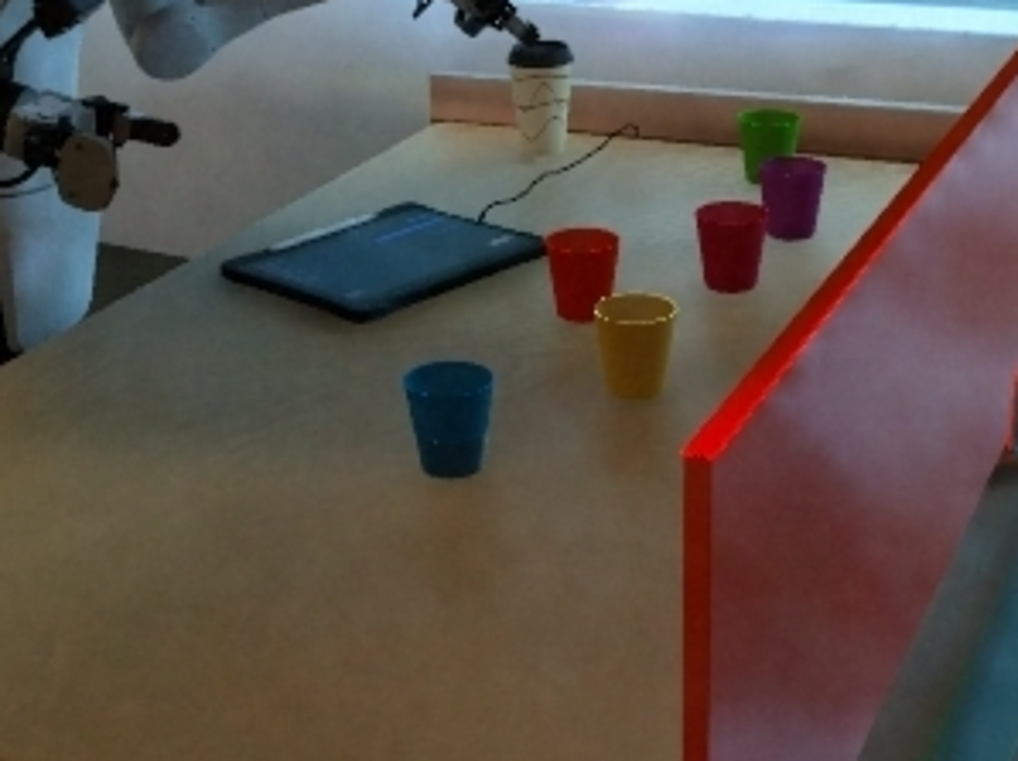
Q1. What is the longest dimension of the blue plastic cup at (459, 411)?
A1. about 0.4 feet

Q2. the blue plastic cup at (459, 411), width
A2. about 0.2 feet

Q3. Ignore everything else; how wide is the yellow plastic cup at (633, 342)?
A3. about 0.2 feet

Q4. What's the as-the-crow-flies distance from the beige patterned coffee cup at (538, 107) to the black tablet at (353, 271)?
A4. about 1.8 feet

